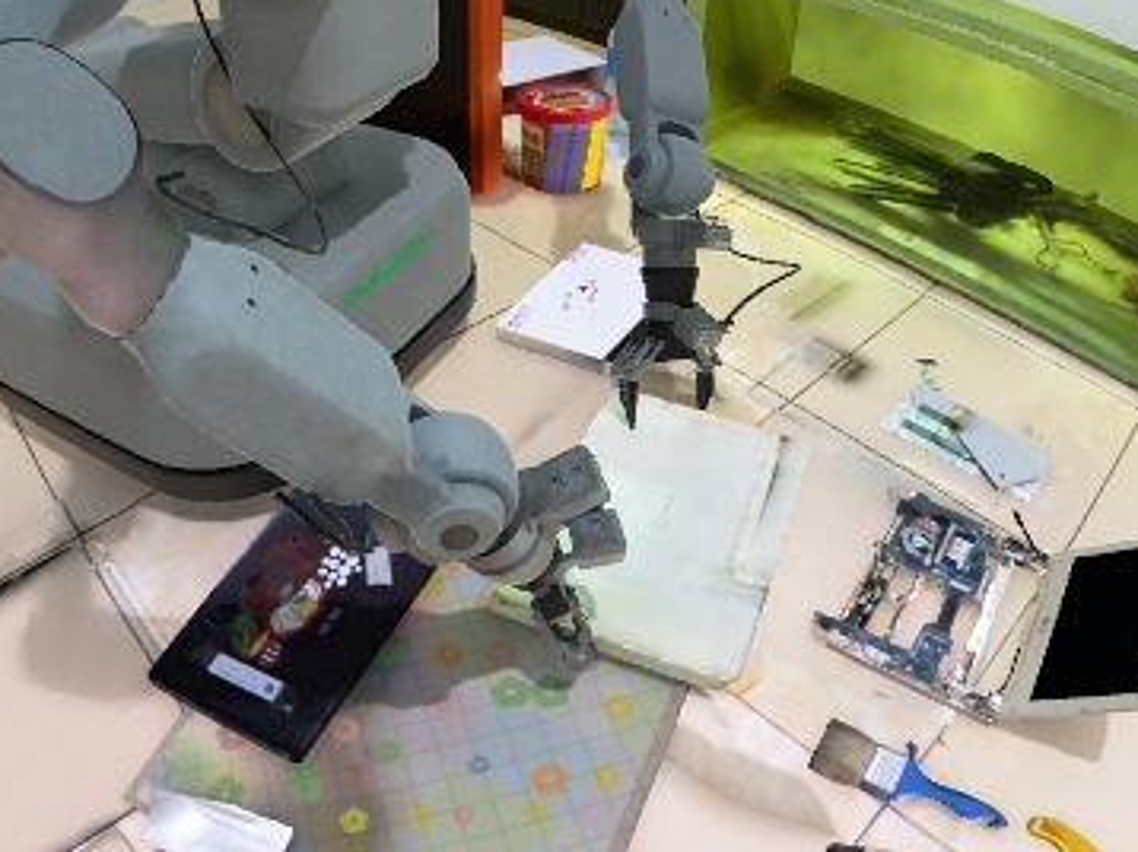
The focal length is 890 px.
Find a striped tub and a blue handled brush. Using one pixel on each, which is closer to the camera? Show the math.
Striped tub: pixel (564, 116), depth ~ 147.4 cm
Blue handled brush: pixel (859, 767), depth ~ 74.0 cm
Compare the depths: 74.0 < 147.4
Closer to the camera: blue handled brush
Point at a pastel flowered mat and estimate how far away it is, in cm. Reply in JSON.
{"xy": [484, 735], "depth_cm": 76.2}
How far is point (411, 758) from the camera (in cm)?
73.8
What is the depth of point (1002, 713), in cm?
76.8
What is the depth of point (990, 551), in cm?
95.4
